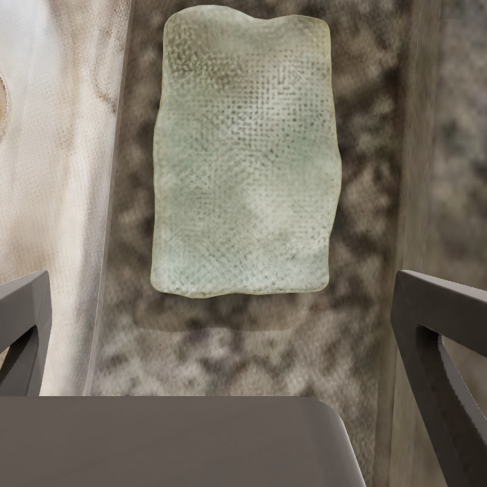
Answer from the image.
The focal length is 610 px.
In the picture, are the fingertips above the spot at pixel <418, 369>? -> Yes
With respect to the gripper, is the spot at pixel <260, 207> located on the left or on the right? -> Right
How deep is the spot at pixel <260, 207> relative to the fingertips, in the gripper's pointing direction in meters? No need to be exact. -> 0.07 m
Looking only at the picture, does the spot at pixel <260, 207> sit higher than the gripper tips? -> Yes
